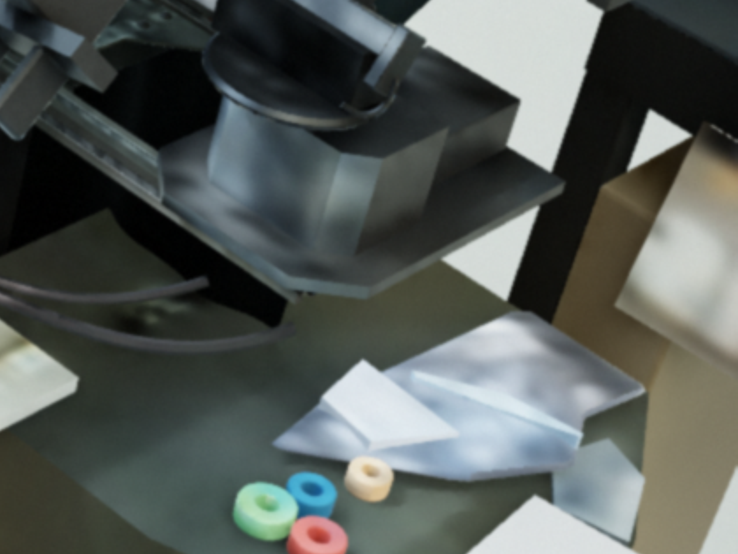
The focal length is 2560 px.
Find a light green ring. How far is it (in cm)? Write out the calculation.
Location: (259, 505)
Edges: (235, 501), (294, 521)
Size in pixels = √((294 - 235)² + (521 - 501)²) = 62 px
Physical size ≈ 3.8 cm
Depth = focal length × physical size / size in pixels = 2560 × 3.8 / 62 = 156.9 cm
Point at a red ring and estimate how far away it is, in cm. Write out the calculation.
Location: (320, 547)
Edges: (289, 534), (344, 552)
Size in pixels = √((344 - 289)² + (552 - 534)²) = 58 px
Physical size ≈ 3.4 cm
Depth = focal length × physical size / size in pixels = 2560 × 3.4 / 58 = 150.1 cm
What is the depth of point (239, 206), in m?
1.398
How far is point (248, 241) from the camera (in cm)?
137.1
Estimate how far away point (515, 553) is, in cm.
156.9
